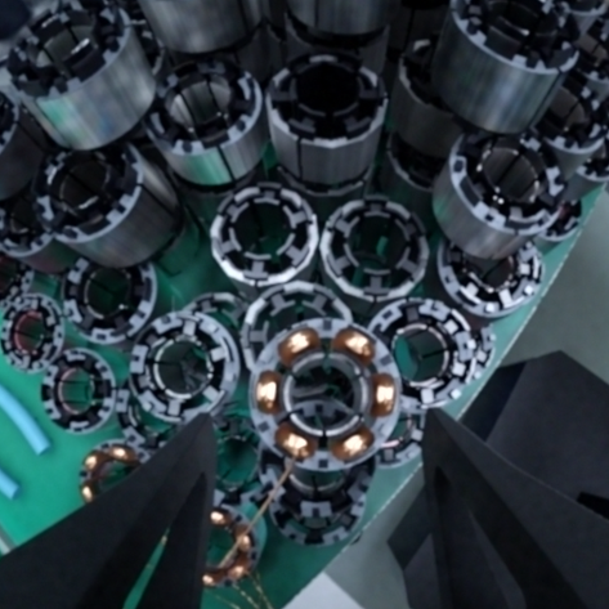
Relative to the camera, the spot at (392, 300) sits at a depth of 0.15 m.
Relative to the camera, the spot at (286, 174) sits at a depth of 0.16 m.
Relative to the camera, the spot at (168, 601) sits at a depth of 0.08 m.
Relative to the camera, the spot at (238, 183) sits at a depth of 0.16 m.
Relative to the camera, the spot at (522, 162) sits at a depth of 0.12 m.
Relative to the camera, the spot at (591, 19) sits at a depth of 0.10 m.
